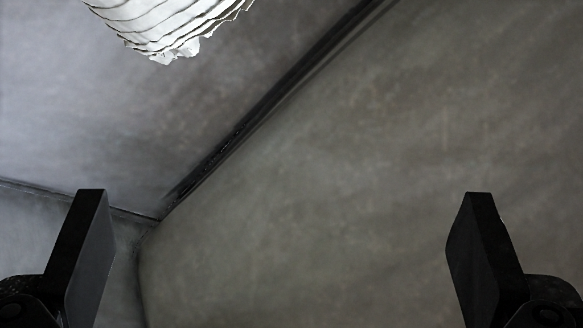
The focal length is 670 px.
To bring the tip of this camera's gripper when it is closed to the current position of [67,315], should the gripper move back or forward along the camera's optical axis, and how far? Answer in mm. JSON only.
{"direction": "back", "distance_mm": 46}

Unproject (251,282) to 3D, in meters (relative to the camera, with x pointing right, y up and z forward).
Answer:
(-0.034, -0.099, 0.568)

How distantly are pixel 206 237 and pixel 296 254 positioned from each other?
0.366 ft

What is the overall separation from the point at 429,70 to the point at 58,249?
0.380m

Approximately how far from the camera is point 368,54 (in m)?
0.529

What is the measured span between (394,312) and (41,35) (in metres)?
0.327

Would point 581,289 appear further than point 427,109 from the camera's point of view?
No

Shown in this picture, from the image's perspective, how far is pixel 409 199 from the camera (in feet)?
1.568

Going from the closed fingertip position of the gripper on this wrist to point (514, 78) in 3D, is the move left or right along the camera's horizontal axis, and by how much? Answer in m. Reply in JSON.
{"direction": "right", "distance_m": 0.148}

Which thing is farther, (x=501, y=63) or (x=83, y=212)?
(x=501, y=63)

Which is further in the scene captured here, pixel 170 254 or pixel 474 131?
pixel 170 254

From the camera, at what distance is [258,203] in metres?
0.573

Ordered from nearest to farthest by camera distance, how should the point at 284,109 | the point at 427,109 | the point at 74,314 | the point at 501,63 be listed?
the point at 74,314 → the point at 501,63 → the point at 427,109 → the point at 284,109

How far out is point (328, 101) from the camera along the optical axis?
54.4 centimetres

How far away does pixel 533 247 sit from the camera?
42.2 cm

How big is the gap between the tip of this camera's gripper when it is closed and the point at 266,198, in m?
0.387

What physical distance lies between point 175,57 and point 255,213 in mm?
176

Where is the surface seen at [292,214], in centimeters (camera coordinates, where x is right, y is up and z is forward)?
(0.1, -4.1, 54.5)

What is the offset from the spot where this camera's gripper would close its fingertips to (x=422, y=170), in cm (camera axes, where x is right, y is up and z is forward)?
(9.5, 0.4, 29.2)

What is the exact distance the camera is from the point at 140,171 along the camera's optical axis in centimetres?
66.0

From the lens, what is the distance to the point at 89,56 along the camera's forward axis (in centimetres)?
52.8

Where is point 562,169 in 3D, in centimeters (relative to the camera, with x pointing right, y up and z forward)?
(16.6, -0.3, 41.4)

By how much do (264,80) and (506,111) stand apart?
8.97 inches

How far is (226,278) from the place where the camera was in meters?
0.588

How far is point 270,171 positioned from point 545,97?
9.26 inches

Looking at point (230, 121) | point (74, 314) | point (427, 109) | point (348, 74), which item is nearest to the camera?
point (74, 314)

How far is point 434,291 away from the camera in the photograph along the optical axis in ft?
1.515
